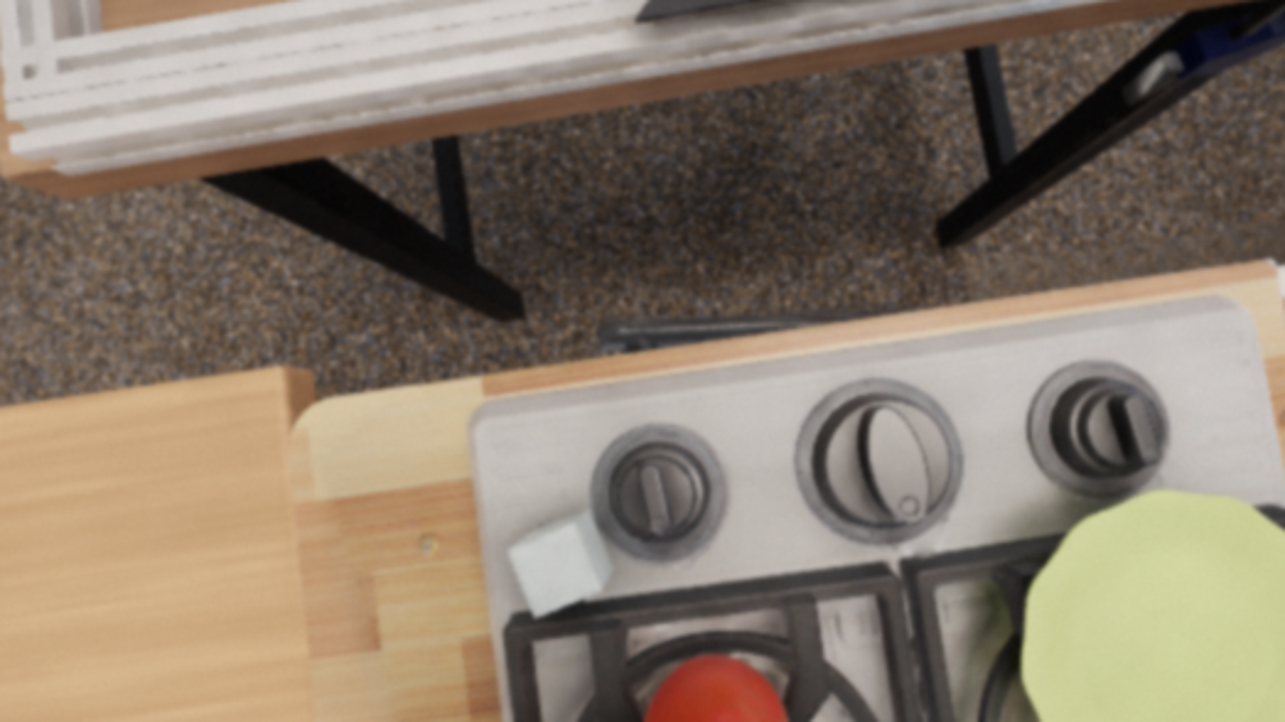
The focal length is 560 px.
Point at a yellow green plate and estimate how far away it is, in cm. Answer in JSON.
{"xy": [1146, 671], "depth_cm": 17.3}
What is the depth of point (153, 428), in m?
0.246
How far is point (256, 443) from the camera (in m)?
0.245
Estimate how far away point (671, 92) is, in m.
0.244
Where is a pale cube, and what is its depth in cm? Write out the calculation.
Pixel: (563, 551)
Endpoints: (518, 581), (604, 545)
Size in the image = √((604 - 518)² + (581 - 545)²) = 93 px
Real size ≈ 3.0 cm
Distance from the camera = focal length · real size / size in the image = 560 · 3.0 / 93 = 18.1 cm
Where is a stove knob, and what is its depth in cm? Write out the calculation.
Pixel: (657, 514)
Endpoints: (658, 440), (658, 544)
Size in the image = 544 - 440 = 104 px
Real size ≈ 3.5 cm
Distance from the camera = focal length · real size / size in the image = 560 · 3.5 / 104 = 18.8 cm
